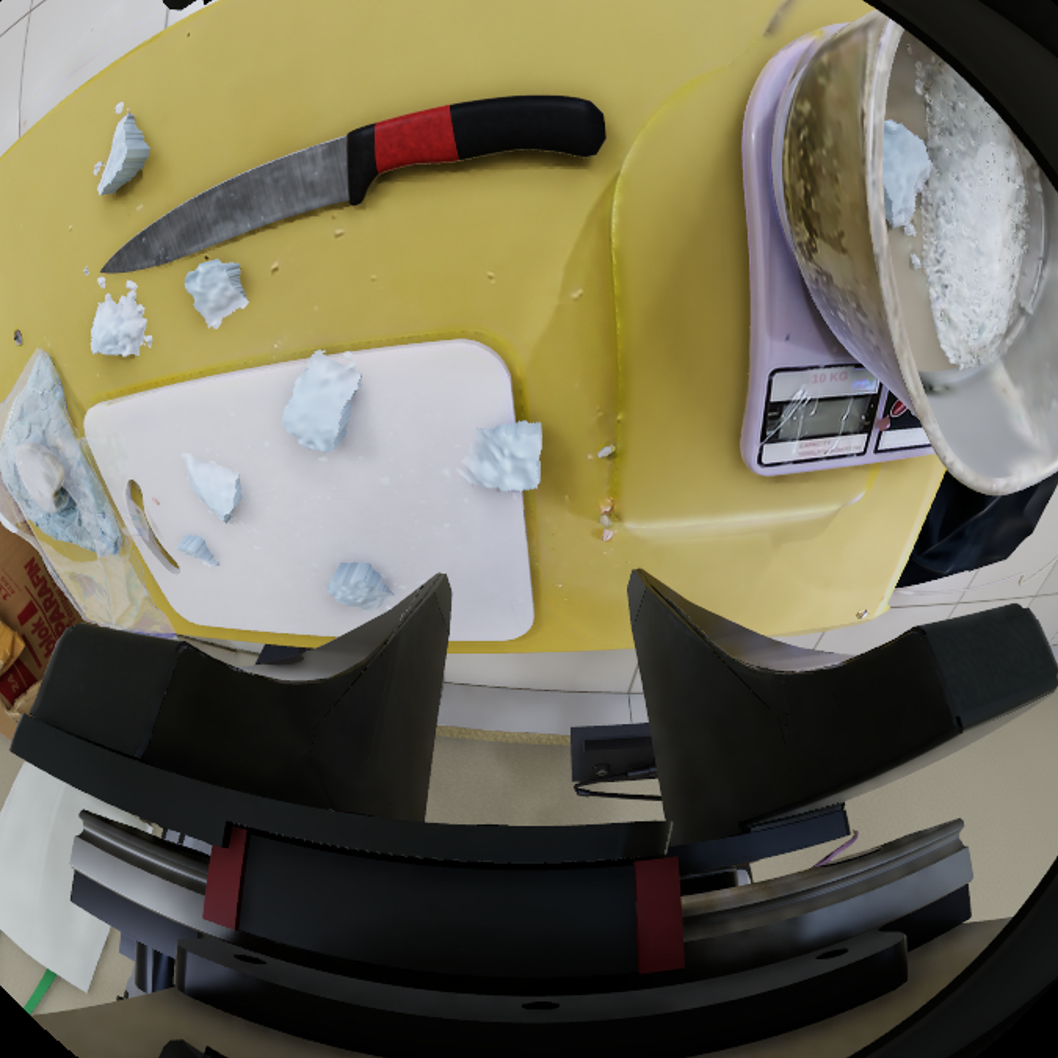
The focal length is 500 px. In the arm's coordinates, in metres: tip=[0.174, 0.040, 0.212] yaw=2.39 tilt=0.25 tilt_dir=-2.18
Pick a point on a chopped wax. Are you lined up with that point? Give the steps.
Chopped wax: at (967, 223)
Spot straight below the gripper: (544, 402)
Gap right in the picture ≈ 0.185 m
Gap up in the picture ≈ 0.118 m
Picture right, in the arm's axes = (cos(yaw), sin(yaw)) = (cos(2.39), sin(2.39)) = (-0.731, 0.683)
Picture up, in the arm's axes = (-sin(yaw), cos(yaw)) = (-0.683, -0.731)
Move = gap right · picture right + gap up · picture up = 0.185 · (-0.731, 0.683) + 0.118 · (-0.683, -0.731) = (-0.216, 0.040) m
New position = tip + move = (0.174, 0.040) + (-0.216, 0.040) = (-0.042, 0.080) m
Length of the move = √((-0.216)² + 0.040²) = 0.220 m
Lined up (within 0.02 m)? 0.220 ≥ 0.02, so no
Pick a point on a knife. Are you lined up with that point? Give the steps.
Knife: at (265, 188)
Spot straight below the gripper: (544, 402)
Gap right in the picture ≈ -0.132 m
Gap up in the picture ≈ 0.122 m
Picture right, in the arm's axes = (cos(yaw), sin(yaw)) = (cos(2.39), sin(2.39)) = (-0.731, 0.683)
Picture up, in the arm's axes = (-sin(yaw), cos(yaw)) = (-0.683, -0.731)
Move = gap right · picture right + gap up · picture up = -0.132 · (-0.731, 0.683) + 0.122 · (-0.683, -0.731) = (0.013, -0.179) m
New position = tip + move = (0.174, 0.040) + (0.013, -0.179) = (0.187, -0.139) m
Length of the move = √(0.013² + (-0.179)²) = 0.179 m
Lined up (within 0.02 m)? 0.179 ≥ 0.02, so no
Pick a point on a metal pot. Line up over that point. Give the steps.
Metal pot: at (875, 318)
Spot straight below the gripper: (544, 402)
Gap right in the picture ≈ 0.105 m
Gap up in the picture ≈ 0.072 m
Picture right, in the arm's axes = (cos(yaw), sin(yaw)) = (cos(2.39), sin(2.39)) = (-0.731, 0.683)
Picture up, in the arm's axes = (-sin(yaw), cos(yaw)) = (-0.683, -0.731)
Move = gap right · picture right + gap up · picture up = 0.105 · (-0.731, 0.683) + 0.072 · (-0.683, -0.731) = (-0.126, 0.019) m
New position = tip + move = (0.174, 0.040) + (-0.126, 0.019) = (0.048, 0.059) m
Length of the move = √((-0.126)² + 0.019²) = 0.127 m
Lined up already (within 0.02 m)? 0.127 ≥ 0.02, so no
